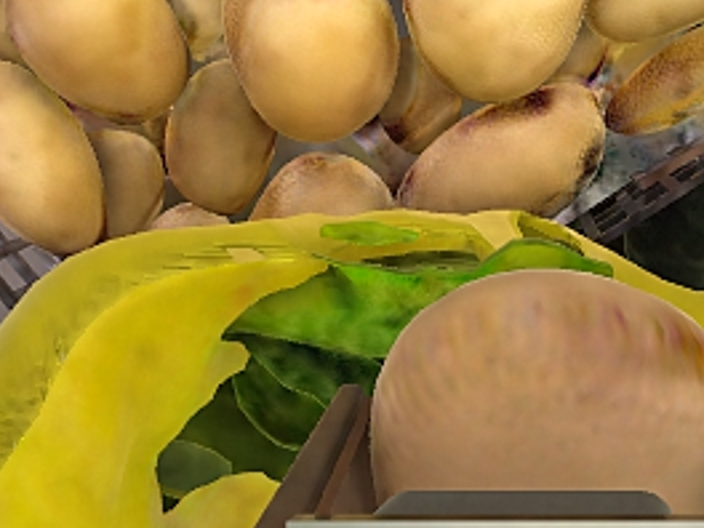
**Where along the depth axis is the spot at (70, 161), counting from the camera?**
roughly 50 centimeters

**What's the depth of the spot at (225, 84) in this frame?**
roughly 50 centimeters

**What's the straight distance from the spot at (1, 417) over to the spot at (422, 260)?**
roughly 17 centimeters

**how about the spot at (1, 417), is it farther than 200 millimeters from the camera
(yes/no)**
yes

